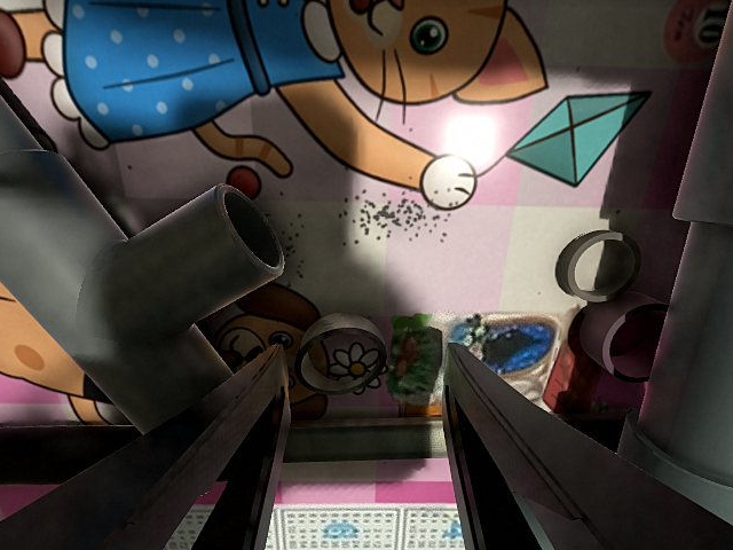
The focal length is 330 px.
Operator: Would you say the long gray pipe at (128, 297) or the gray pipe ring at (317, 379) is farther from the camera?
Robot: the gray pipe ring
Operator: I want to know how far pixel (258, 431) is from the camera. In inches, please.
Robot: 3.4 in
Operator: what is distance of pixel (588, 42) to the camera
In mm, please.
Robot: 82 mm
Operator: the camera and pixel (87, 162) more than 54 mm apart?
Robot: yes
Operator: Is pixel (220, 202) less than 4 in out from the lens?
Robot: yes
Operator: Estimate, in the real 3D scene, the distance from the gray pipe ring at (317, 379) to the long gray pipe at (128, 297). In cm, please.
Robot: 5.9 cm
